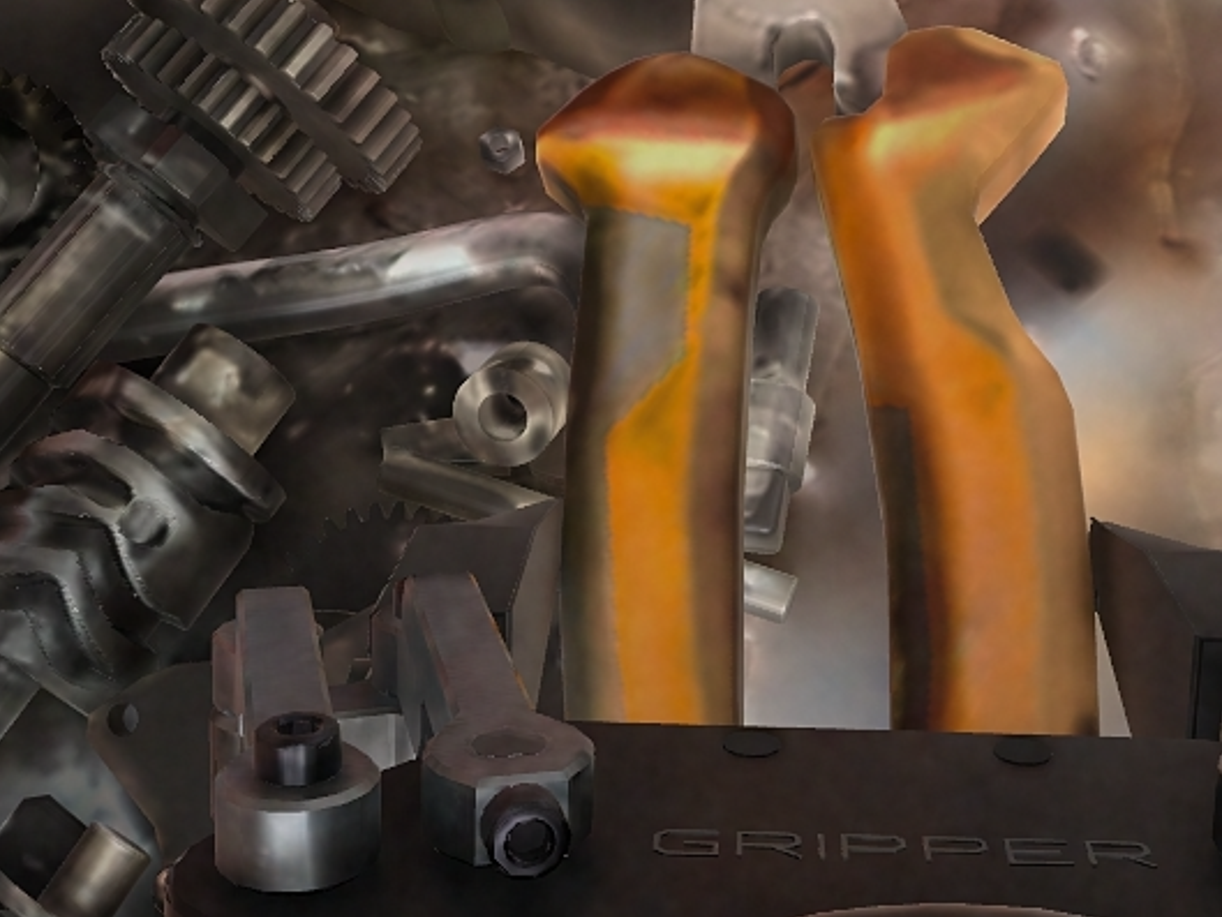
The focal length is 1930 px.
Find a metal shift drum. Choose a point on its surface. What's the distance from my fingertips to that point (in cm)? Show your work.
Where the fingertips would meet: at (823, 524), depth ≈ 23.8 cm
Metal shift drum: at (179, 470), depth ≈ 32.2 cm
Forward = object depth - fingertip depth = 32.2 - 23.8 = 8.4 cm
Right of the fingertips ≈ -10.6 cm
Down from the fingertips ≈ 0.1 cm
Distance = sqrt(forward^2 + right^2 + down^2) = sqrt(8.4^2 + (-10.6)^2 + 0.1^2) = 13.5 cm
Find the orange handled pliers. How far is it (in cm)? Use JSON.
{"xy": [703, 128], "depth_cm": 25.4}
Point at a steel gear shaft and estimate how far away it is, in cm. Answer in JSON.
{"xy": [287, 144], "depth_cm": 34.4}
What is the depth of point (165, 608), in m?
0.319
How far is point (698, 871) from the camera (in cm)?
12.3
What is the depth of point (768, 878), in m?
0.122
